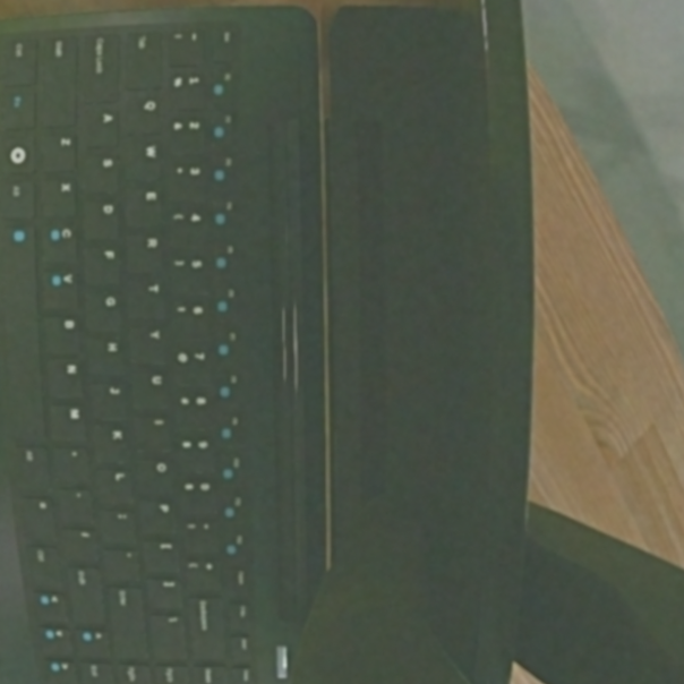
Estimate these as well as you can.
Q: distance between the black laptop located at (174, 443) and the point at (342, 137)?
It comes to 13.4 cm.

how about the black laptop located at (174, 443), is it farther than 14 cm from the camera
Answer yes or no.
Yes

From this vantage point, how far off is the point at (342, 137)?
It's 21.4 cm away.

Camera-wise, the point at (583, 481) or the point at (538, 543), which is closer?
That would be the point at (538, 543).

